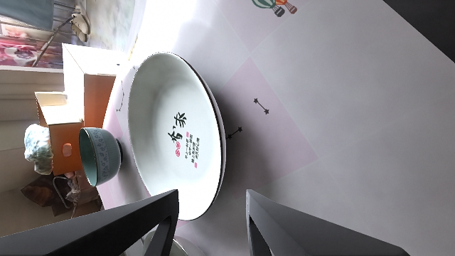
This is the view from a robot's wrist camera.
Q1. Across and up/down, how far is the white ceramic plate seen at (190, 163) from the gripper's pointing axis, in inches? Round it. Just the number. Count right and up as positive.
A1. (-1, -1)

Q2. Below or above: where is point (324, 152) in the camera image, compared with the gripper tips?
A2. above

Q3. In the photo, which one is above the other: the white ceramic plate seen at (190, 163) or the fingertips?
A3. the white ceramic plate seen at (190, 163)

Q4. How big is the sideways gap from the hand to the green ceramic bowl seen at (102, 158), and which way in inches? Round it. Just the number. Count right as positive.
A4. -8

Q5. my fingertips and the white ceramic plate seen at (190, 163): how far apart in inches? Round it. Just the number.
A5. 5

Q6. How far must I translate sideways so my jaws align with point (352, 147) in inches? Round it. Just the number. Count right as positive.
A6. +3

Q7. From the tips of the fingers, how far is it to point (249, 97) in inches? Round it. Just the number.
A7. 4

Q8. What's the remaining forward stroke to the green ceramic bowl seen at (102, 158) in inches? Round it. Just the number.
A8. 8

